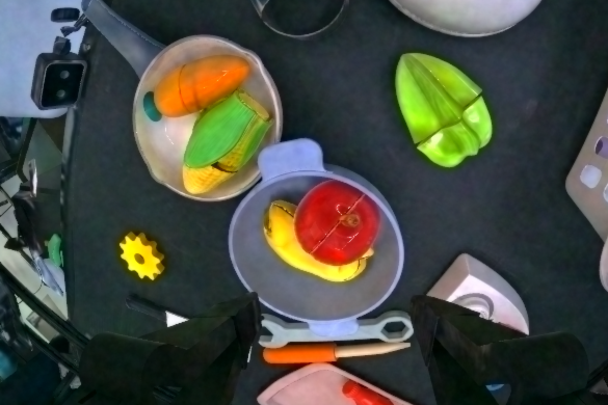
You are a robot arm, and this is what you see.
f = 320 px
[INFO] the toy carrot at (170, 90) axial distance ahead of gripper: 7.3cm.
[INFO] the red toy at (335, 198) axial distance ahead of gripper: 6.3cm.
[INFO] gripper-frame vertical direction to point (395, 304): Down.
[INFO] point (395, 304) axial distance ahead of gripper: 14.9cm.
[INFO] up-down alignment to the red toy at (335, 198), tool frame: 3.7cm up.
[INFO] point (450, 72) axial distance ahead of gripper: 6.7cm.
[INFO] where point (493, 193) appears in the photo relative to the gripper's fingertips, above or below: Above.
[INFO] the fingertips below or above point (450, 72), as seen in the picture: Below.
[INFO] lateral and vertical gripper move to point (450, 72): 7.1cm right; 11.6cm up.
